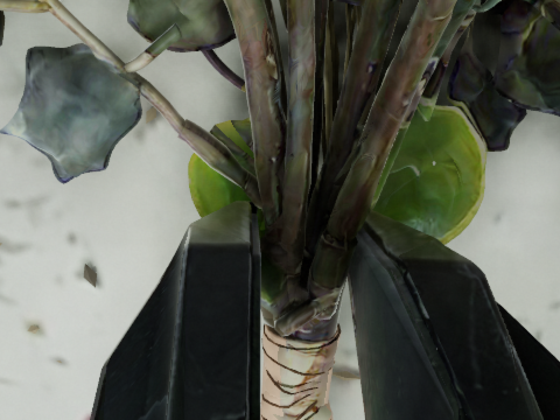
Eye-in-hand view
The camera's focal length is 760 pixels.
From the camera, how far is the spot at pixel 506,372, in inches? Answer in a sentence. The z-distance from the camera to the spot at pixel 506,372 is 2.7in.
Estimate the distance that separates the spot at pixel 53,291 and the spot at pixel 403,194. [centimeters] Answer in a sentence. The distance from the spot at pixel 53,291 to the spot at pixel 403,194 is 6.6cm.
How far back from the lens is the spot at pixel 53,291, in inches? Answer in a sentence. The distance between the lens and the spot at pixel 53,291 is 5.5in.
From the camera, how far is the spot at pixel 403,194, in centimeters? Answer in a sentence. The distance from the camera to the spot at pixel 403,194 is 11.8cm.
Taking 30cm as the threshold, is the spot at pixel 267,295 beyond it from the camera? no
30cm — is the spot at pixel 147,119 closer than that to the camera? yes
